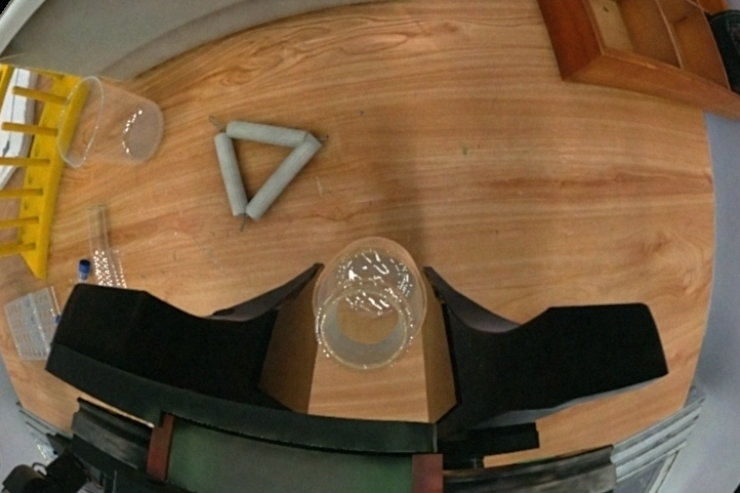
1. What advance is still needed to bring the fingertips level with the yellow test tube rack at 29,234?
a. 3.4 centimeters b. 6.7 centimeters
a. 3.4 centimeters
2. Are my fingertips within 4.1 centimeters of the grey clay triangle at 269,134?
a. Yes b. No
b. No
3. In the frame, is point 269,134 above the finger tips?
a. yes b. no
a. yes
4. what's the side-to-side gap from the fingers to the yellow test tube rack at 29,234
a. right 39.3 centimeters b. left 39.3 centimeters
b. left 39.3 centimeters
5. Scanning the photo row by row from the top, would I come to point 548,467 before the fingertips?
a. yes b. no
b. no
